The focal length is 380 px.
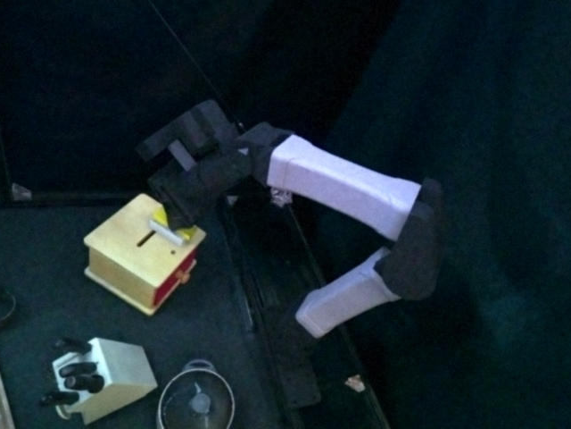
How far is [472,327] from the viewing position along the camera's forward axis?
670 mm

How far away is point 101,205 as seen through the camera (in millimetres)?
820

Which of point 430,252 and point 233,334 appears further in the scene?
point 233,334

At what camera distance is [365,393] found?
0.758m

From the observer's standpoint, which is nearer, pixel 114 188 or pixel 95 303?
pixel 95 303

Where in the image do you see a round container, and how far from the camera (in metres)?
(191, 367), 0.629 metres

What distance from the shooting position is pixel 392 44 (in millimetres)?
707

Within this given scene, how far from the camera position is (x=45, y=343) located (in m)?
0.621

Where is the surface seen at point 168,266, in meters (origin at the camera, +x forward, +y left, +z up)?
(0.663, 0.203, -0.090)

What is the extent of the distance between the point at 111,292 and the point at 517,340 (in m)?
0.696

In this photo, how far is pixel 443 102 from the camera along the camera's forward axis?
2.071 ft

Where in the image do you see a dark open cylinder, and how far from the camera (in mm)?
(2,294), 625 mm

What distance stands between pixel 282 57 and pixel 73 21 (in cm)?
34.1

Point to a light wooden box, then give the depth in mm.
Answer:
(112, 260), 637 mm

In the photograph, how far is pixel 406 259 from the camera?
1.453 feet

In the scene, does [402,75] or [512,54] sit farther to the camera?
[402,75]

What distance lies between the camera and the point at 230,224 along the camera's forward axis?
89.6 centimetres

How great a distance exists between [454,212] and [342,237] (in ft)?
0.880

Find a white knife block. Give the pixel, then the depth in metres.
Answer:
(122,360), 0.556 metres

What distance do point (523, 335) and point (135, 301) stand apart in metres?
0.656

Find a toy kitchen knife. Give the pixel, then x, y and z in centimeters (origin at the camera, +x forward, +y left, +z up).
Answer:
(80, 371), at (47.4, 25.2, -19.3)

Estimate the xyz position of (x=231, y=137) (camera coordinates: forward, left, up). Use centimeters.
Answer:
(53.3, 7.5, 10.8)
